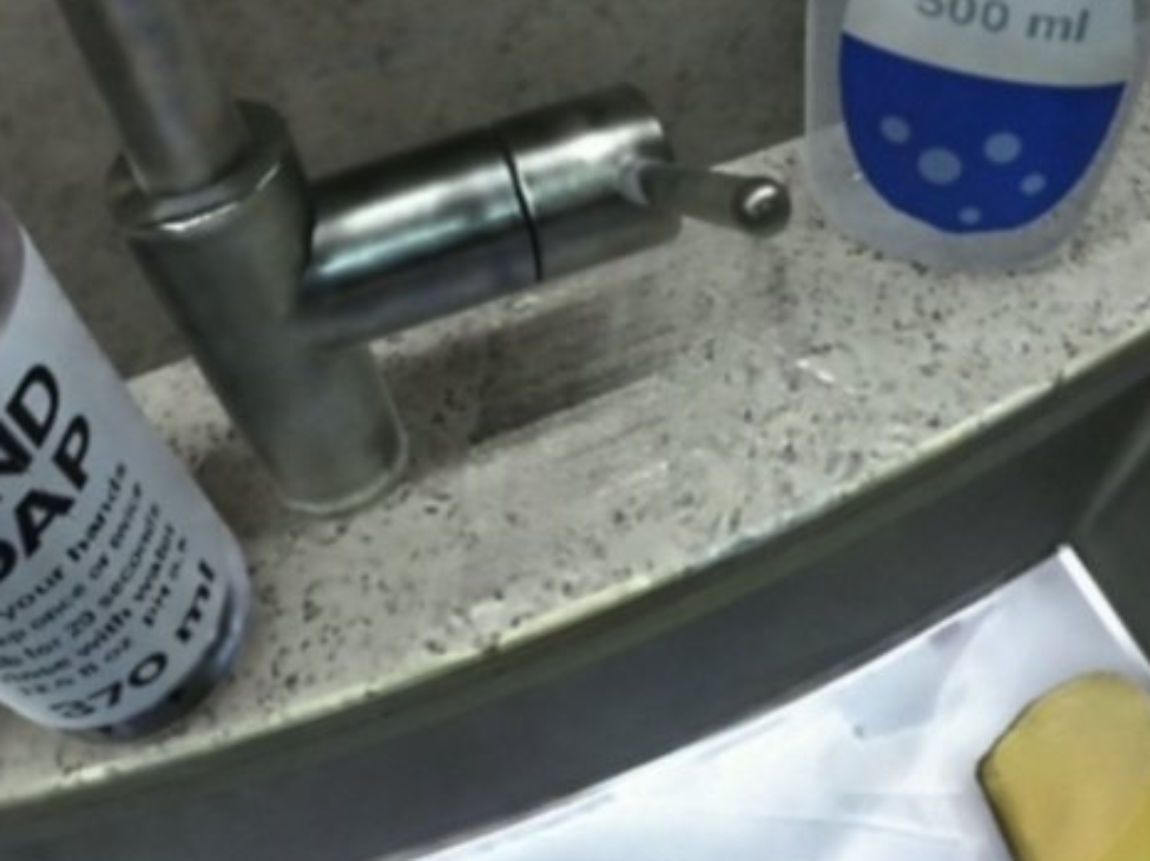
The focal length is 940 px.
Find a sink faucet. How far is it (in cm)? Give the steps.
Location: (307, 285)
Edges: (195, 361), (516, 174)
Apparent size = √((516 - 195)² + (361 - 174)²) = 371 px
Physical size ≈ 7.7 cm
Distance = focal length × physical size / apparent size = 940 × 7.7 / 371 = 19.5 cm
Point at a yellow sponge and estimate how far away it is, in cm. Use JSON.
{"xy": [1111, 832], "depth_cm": 25.1}
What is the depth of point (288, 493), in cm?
22.9
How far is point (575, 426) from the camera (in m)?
0.249
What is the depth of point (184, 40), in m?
0.146
